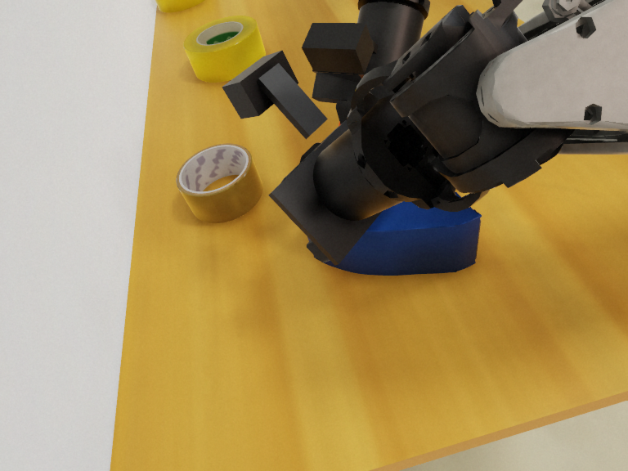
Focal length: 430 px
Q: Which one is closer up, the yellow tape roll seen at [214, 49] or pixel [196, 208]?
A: pixel [196, 208]
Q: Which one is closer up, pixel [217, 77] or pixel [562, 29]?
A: pixel [562, 29]
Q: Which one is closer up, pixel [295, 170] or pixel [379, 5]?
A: pixel [295, 170]
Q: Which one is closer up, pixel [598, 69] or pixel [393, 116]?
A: pixel [598, 69]
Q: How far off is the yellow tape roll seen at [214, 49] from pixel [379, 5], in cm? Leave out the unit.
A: 40.5
